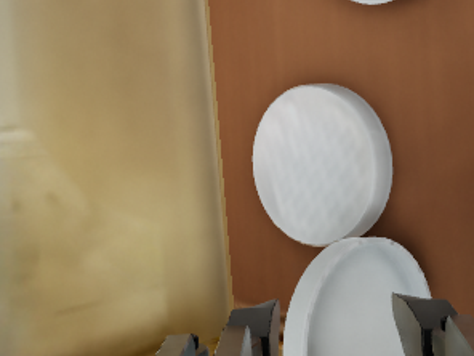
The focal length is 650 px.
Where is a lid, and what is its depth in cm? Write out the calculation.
Location: (346, 153)
Edges: (322, 83), (322, 246)
Span in pixels = 246 - 83 = 163 px
True span ≈ 8.6 cm
Depth = focal length * true span / span in pixels = 650 * 8.6 / 163 = 34.3 cm
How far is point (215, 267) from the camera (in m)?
0.45
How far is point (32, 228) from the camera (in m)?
0.36
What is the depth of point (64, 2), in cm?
39.2
